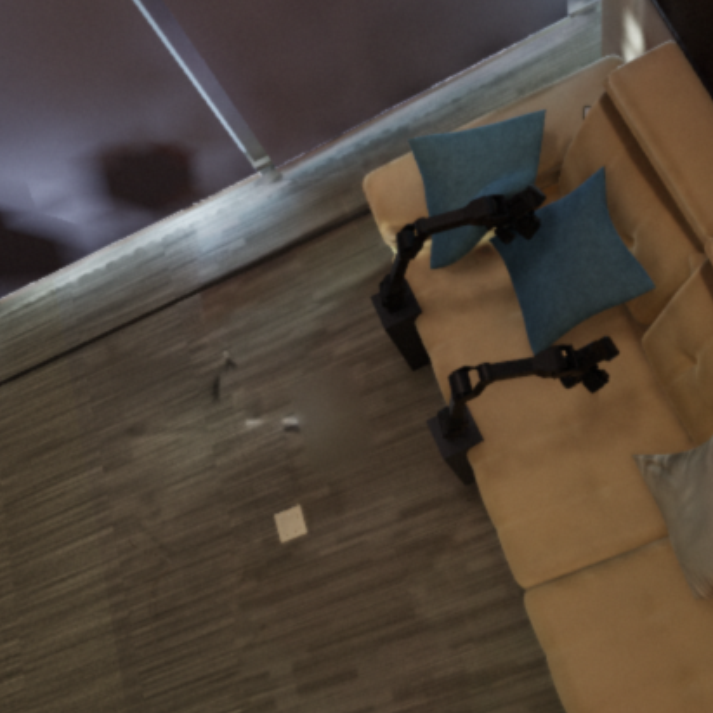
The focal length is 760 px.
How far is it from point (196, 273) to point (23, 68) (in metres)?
1.079

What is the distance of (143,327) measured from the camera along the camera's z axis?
3.416 meters

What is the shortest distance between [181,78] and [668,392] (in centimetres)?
205.3

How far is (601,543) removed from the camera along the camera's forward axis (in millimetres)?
2117

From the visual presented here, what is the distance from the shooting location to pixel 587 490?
85.79 inches

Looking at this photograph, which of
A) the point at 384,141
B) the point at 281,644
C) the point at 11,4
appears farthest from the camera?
the point at 384,141

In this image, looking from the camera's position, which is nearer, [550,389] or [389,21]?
[550,389]

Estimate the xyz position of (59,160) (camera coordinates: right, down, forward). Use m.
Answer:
(-1.166, -0.767, 3.030)

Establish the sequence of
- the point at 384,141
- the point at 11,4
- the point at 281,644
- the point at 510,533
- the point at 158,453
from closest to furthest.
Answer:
the point at 510,533
the point at 11,4
the point at 281,644
the point at 158,453
the point at 384,141

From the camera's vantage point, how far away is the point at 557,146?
2.458 meters

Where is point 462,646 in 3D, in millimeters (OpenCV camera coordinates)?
(361, 990, 2531)

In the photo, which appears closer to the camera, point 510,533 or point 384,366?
point 510,533

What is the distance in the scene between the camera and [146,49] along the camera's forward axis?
2726mm

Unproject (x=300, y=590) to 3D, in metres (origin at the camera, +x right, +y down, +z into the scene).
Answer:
(-0.206, 0.870, 2.768)

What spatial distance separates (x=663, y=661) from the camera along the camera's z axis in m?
1.961

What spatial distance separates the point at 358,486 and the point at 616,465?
3.349 feet

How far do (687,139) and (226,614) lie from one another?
221.7cm

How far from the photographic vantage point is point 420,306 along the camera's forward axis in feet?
8.436

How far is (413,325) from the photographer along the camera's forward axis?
261.7 centimetres

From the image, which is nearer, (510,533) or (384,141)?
(510,533)

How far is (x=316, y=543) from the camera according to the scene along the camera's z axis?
9.234 feet

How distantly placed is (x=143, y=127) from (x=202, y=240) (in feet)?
2.009

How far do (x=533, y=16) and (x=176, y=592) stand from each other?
271.6cm
